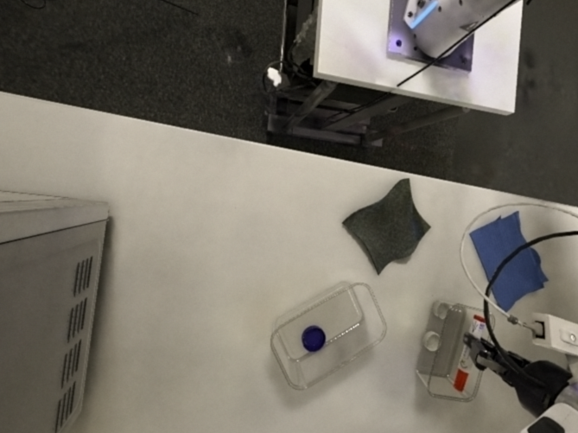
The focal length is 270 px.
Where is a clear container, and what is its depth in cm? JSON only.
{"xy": [344, 320], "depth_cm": 48.8}
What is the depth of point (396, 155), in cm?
153.2
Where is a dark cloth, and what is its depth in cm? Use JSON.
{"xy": [395, 219], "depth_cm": 50.2}
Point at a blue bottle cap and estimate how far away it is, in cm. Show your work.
Position in the image: (316, 340)
Edge pixels: (313, 325), (313, 351)
Size in the image = 351 - 325 = 26 px
Actual size ~ 4.7 cm
Depth = focal length * actual size / size in the image = 270 * 4.7 / 26 = 48.8 cm
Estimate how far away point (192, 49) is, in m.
1.254
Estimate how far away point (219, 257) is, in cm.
43.4
